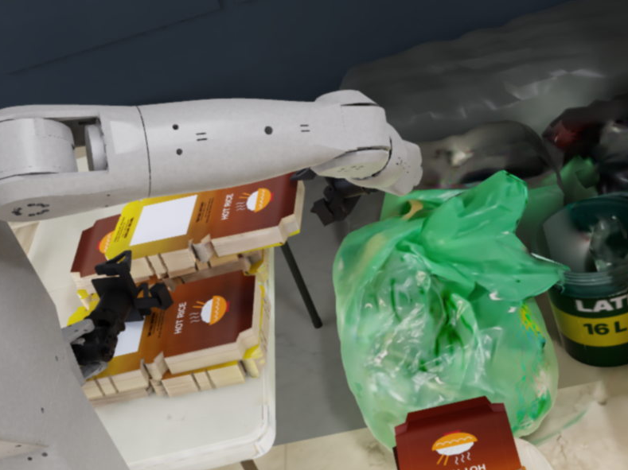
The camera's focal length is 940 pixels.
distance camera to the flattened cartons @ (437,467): 1.7 meters
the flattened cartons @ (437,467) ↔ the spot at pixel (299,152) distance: 0.7 meters
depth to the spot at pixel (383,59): 3.4 meters
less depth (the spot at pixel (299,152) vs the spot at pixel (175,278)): the spot at pixel (299,152)
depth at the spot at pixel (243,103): 1.2 meters
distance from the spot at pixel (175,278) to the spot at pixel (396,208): 0.9 meters
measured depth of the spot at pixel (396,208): 2.6 meters
